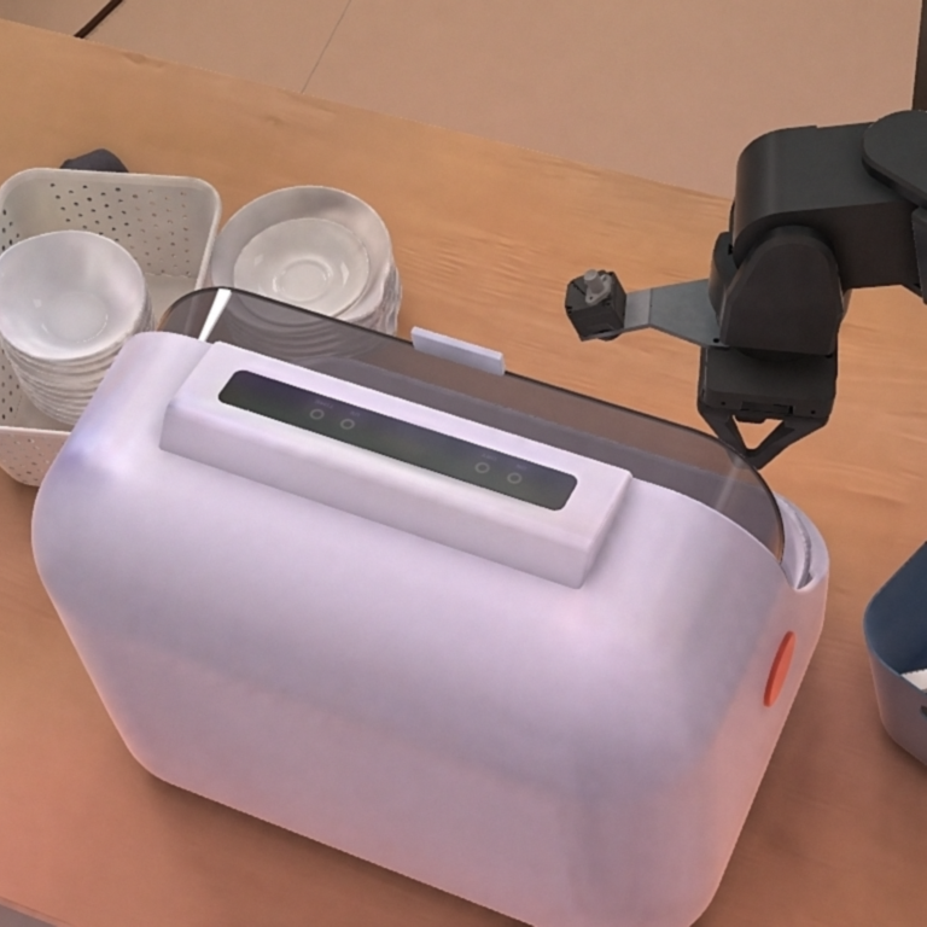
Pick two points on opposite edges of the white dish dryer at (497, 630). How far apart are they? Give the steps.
Real size ≈ 39.9 cm
Edge pixels: (55, 458), (777, 740)
Size in pixels = √((777 − 55)² + (740 − 458)²) = 775 px
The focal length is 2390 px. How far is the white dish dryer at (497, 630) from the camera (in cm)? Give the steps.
Depth = focal length × real size ÷ size in pixels = 2390 × 39.9 ÷ 775 = 123.0 cm
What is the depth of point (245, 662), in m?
1.164
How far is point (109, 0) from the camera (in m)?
2.779
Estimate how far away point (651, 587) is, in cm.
110.4
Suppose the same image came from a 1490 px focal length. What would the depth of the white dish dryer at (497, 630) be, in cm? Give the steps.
Depth = focal length × real size ÷ size in pixels = 1490 × 39.9 ÷ 775 = 76.7 cm
